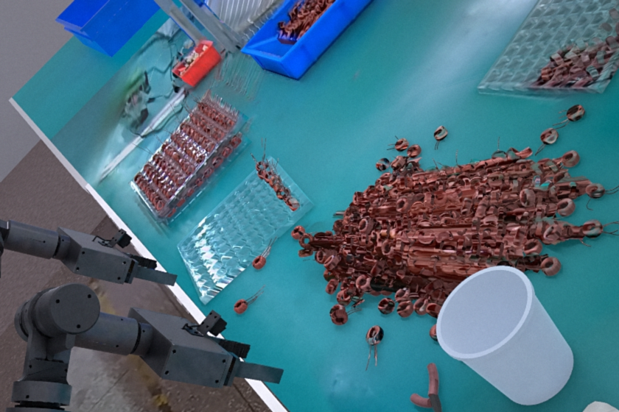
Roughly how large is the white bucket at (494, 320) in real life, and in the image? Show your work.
True span: about 17.5 cm
Opposite edges: (457, 285), (561, 389)
Span in the image = sqrt((561 - 457)^2 + (389 - 285)^2) = 147 px
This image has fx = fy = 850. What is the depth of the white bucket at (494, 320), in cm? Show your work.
Distance from the camera = focal length * true span / span in the image = 850 * 17.5 / 147 = 101.2 cm
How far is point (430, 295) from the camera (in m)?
1.26
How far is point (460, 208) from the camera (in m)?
1.32
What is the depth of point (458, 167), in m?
1.39
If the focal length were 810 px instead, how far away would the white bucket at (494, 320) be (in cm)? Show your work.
Distance from the camera = focal length * true span / span in the image = 810 * 17.5 / 147 = 96.4 cm
